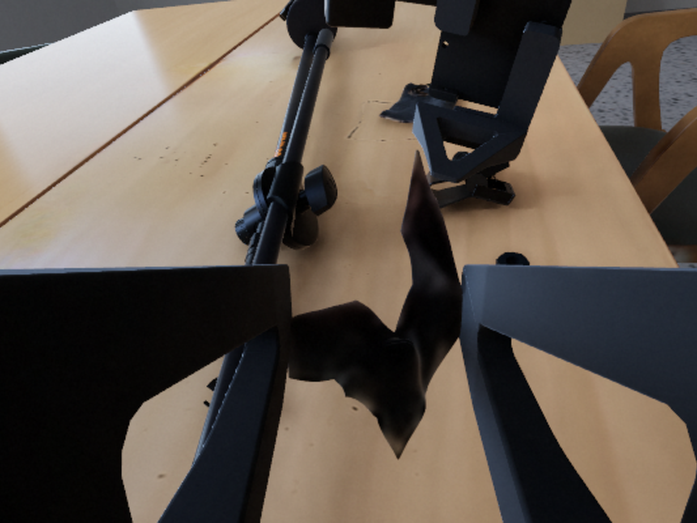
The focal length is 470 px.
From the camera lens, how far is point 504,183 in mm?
405

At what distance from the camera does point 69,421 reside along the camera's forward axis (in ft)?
0.087

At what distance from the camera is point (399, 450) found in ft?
0.324

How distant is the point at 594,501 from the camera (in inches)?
2.39

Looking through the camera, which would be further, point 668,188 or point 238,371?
point 668,188

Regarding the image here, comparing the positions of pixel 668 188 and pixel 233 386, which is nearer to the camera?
pixel 233 386

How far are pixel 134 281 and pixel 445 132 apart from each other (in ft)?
0.890

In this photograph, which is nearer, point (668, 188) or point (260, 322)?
point (260, 322)

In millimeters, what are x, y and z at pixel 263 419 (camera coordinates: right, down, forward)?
(-13, 24, 70)

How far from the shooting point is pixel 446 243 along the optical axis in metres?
0.086

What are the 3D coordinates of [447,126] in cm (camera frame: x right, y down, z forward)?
(5.9, -8.1, 27.8)

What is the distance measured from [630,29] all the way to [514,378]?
1.289m

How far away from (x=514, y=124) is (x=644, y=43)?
1.076 m

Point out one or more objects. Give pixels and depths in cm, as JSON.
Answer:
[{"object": "black stand", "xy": [270, 216], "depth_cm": 32.8}]

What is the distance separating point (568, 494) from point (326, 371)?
0.158 ft

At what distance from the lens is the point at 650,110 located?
1160mm

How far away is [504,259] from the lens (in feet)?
1.044

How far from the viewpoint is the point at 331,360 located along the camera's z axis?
94 millimetres
